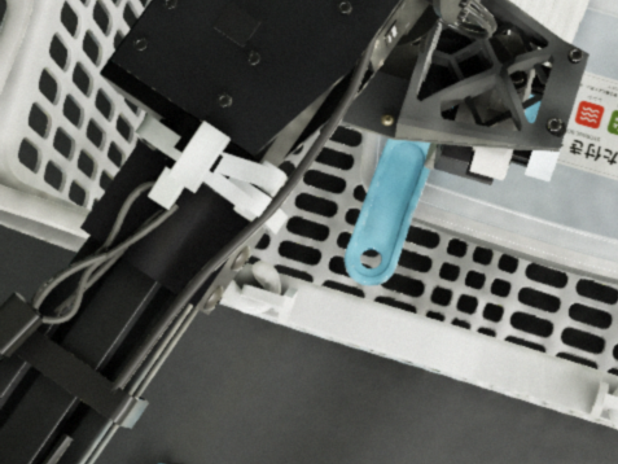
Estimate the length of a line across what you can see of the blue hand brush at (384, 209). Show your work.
Physical span: about 2.6 cm
Edges: (364, 202), (411, 219)
Span in pixels = sqrt((411 - 364)^2 + (219 - 202)^2) = 50 px
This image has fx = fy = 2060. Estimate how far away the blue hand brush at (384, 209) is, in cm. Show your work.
Distance from the camera = focal length * physical span / span in pixels = 2060 * 2.6 / 50 = 107.1 cm
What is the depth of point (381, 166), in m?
1.053
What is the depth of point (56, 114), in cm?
95.5
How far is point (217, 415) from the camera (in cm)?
111.4
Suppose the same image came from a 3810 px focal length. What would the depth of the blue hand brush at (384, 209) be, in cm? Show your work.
Distance from the camera = focal length * physical span / span in pixels = 3810 * 2.6 / 50 = 198.1 cm
